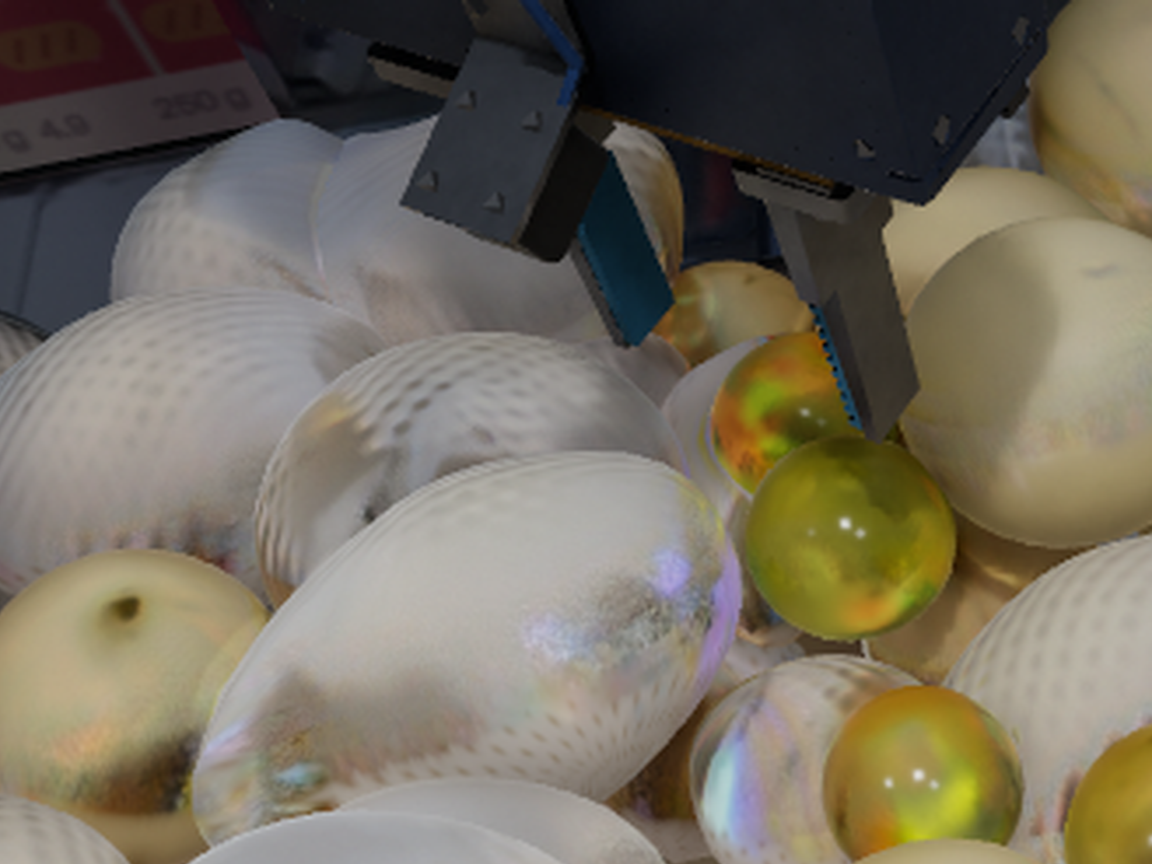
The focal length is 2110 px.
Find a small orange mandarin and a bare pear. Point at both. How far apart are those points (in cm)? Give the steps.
Small orange mandarin: pixel (880, 792), depth: about 45.3 cm
Bare pear: pixel (1024, 425), depth: about 49.2 cm
Difference across the image: about 8.7 cm
Depth difference = 49.2 - 45.3 = 3.9 cm
Straight-line distance = sqrt(difference across the image^2 + depth difference^2) = sqrt(8.7^2 + 3.9^2) = 9.5 cm
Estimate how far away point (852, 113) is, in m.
0.34
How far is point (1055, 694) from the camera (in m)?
0.47
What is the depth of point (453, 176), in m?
0.38
